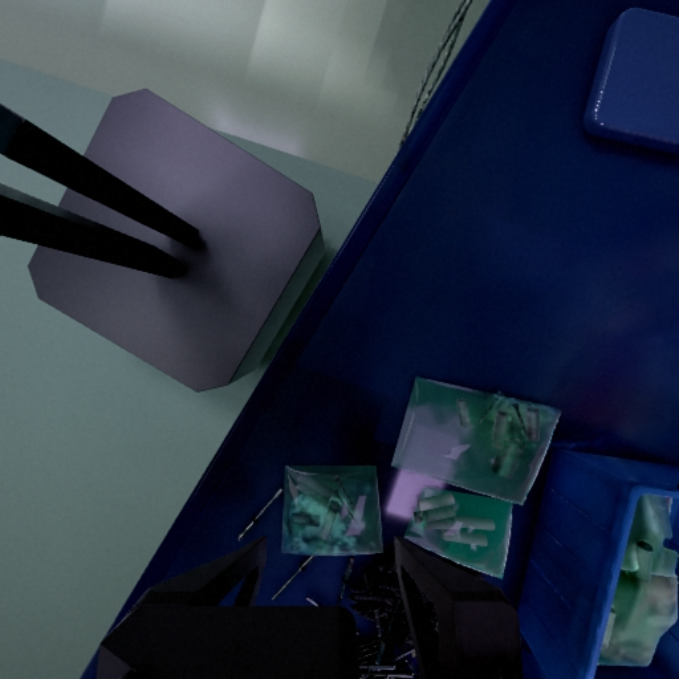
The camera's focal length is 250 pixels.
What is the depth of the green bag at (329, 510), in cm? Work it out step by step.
Physical size ≈ 6.2 cm
Opposite edges: (283, 510), (378, 510)
Size in pixels = 378 - 283 = 95 px
Depth = focal length × physical size / size in pixels = 250 × 6.2 / 95 = 16.3 cm
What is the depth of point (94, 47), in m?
0.838
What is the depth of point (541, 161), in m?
0.152
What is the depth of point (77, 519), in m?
0.961
